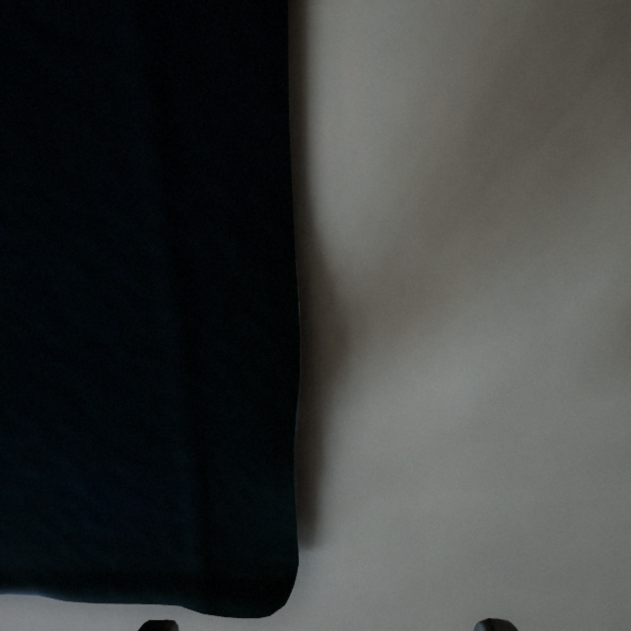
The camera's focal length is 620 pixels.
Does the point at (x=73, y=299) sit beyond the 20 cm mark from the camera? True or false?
false

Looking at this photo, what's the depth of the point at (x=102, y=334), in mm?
98

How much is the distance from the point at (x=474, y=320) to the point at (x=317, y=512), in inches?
1.9

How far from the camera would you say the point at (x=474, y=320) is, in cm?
10.5

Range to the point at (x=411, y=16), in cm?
8.4

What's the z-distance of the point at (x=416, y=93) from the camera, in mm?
89

